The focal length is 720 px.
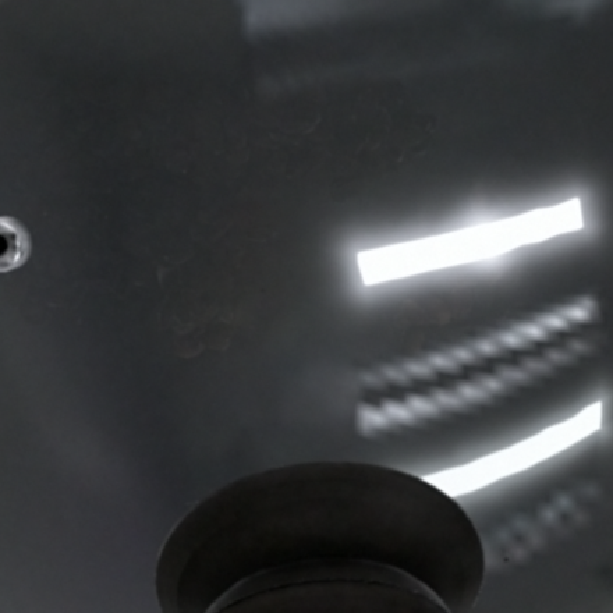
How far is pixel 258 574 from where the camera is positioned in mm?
108

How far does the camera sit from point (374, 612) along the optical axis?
9.9cm

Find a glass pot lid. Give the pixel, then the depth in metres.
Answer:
(493,197), 0.108 metres

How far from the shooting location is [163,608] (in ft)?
0.42

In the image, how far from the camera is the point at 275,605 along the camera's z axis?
100 millimetres
